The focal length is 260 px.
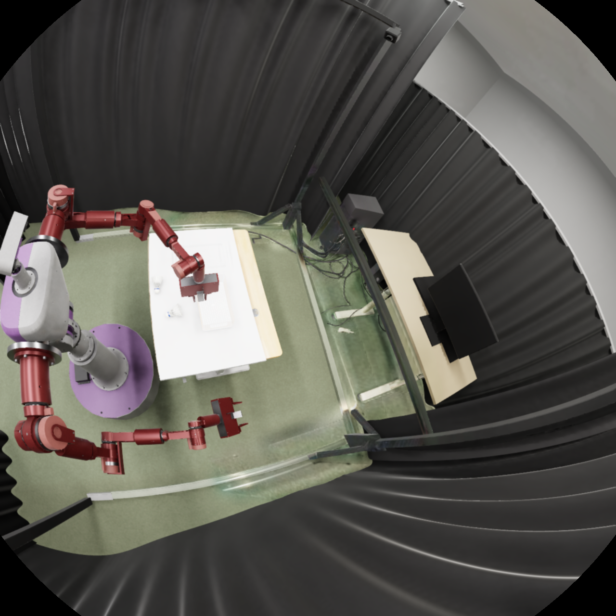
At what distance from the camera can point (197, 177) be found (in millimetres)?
1890

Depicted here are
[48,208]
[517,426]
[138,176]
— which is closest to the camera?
[48,208]

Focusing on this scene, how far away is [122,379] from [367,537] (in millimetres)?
1396

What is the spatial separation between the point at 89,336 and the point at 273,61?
75.28 inches

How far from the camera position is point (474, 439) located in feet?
3.035

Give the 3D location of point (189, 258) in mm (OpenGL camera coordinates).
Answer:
(-401, 169, -823)

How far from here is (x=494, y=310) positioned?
164.2 cm

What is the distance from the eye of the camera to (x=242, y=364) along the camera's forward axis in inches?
45.43

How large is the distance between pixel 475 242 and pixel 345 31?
5.921 feet

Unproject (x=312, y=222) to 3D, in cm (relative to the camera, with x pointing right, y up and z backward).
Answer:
(4.1, 86.9, -257.0)

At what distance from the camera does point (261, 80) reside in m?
1.317

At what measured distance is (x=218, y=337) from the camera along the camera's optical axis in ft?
3.809

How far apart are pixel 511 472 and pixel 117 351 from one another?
2087 millimetres

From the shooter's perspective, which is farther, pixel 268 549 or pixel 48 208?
pixel 268 549

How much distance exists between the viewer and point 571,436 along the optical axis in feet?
1.865

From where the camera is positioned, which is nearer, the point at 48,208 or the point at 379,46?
the point at 48,208

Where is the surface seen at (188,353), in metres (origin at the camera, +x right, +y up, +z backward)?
(-0.529, -0.201, -1.073)

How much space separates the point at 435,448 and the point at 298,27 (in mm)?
2698

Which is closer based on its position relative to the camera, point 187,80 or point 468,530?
point 468,530

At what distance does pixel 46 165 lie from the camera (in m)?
1.104

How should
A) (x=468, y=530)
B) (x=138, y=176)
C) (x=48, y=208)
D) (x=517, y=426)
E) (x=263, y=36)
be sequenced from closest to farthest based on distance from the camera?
(x=468, y=530), (x=48, y=208), (x=517, y=426), (x=263, y=36), (x=138, y=176)

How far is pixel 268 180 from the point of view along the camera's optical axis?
84.69 inches

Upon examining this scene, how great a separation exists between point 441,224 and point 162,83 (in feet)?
7.798
